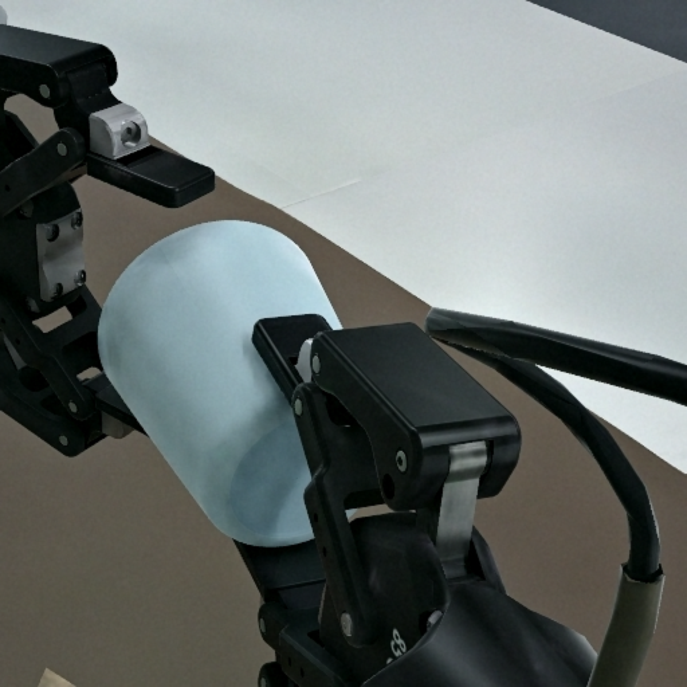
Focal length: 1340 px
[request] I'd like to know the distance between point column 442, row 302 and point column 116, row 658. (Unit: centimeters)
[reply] 39.8
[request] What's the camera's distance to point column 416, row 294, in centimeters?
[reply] 97.9
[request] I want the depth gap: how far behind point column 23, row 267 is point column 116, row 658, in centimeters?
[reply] 20.9
